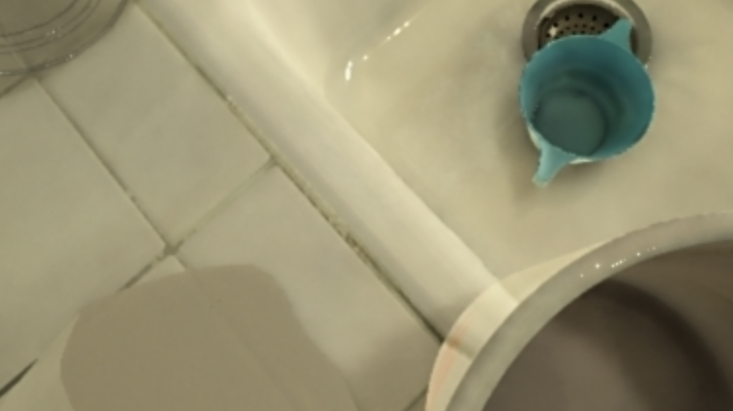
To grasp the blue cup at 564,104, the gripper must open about 4 inches.
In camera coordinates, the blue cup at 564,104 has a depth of 18 inches.
